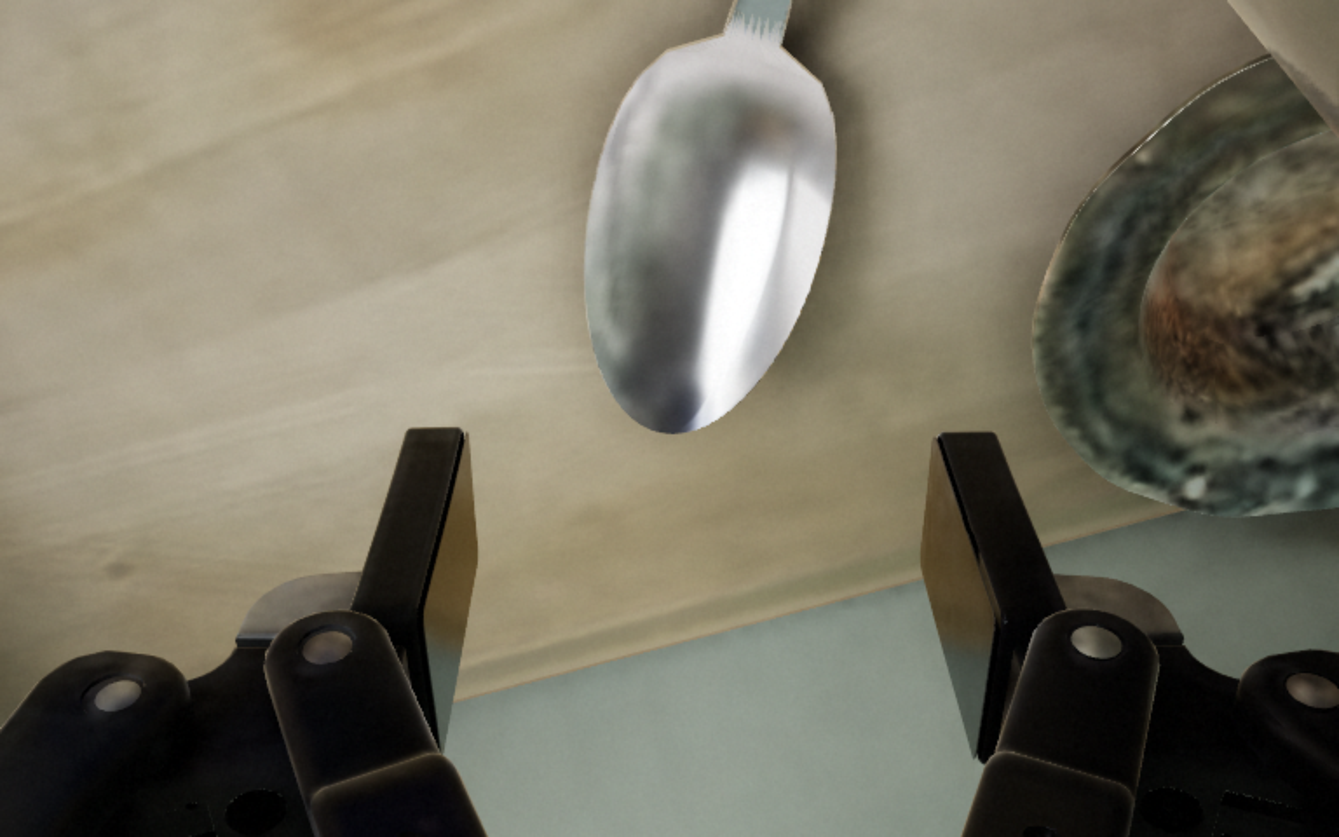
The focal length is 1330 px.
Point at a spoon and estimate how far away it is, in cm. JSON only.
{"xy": [712, 279], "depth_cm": 22.1}
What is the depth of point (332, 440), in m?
0.26
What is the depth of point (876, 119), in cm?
21.5
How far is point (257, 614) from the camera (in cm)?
13.7
